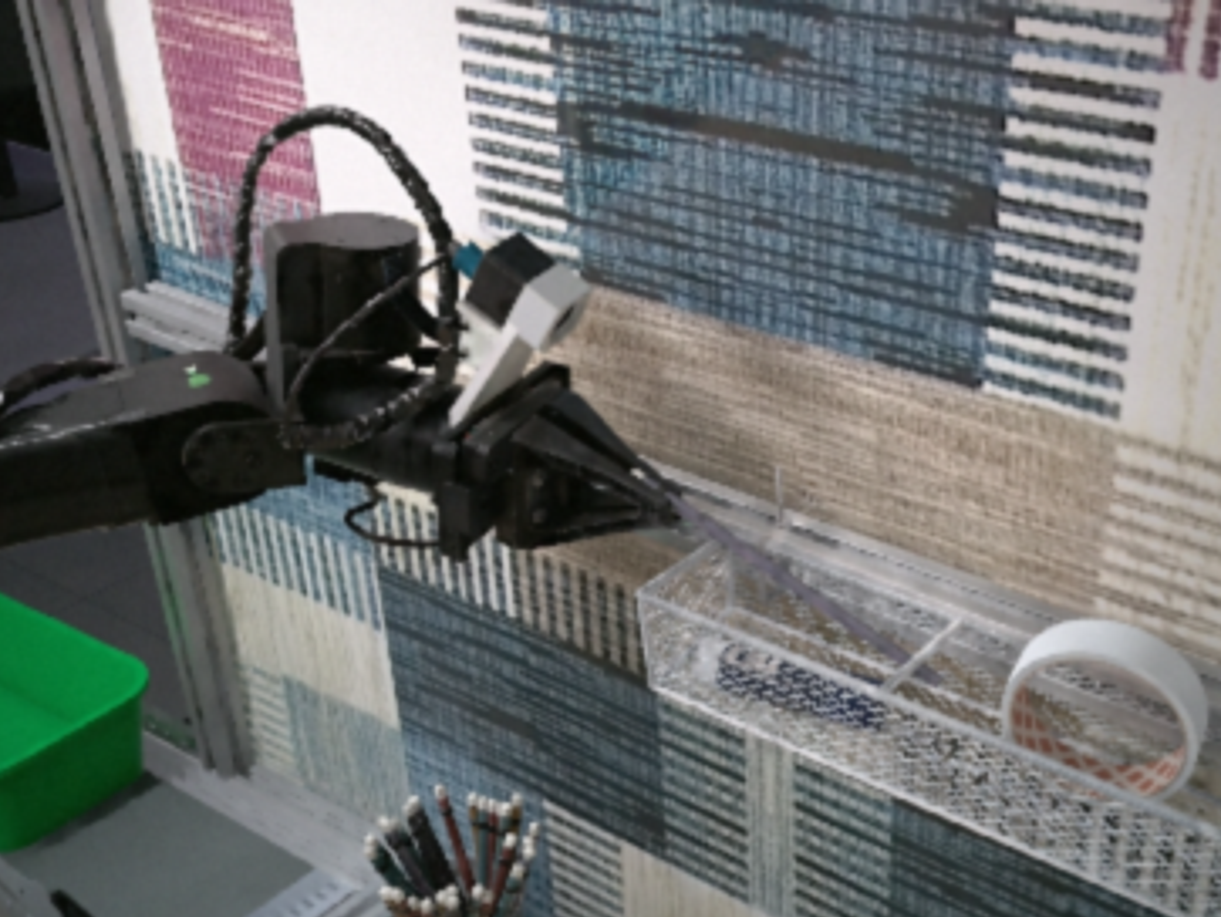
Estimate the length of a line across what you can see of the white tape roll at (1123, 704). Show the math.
True size ~ 8.4 cm
Edges: (1019, 662), (1204, 738)
Apparent size = sqrt((1204 - 1019)**2 + (738 - 662)**2) = 200 px
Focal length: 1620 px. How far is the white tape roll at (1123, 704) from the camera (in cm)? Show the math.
Distance = focal length * true size / apparent size = 1620 * 8.4 / 200 = 68.0 cm
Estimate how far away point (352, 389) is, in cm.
80.4
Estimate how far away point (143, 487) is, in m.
0.765
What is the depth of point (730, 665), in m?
0.781
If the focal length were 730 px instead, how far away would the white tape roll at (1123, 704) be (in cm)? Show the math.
Distance = focal length * true size / apparent size = 730 * 8.4 / 200 = 30.7 cm
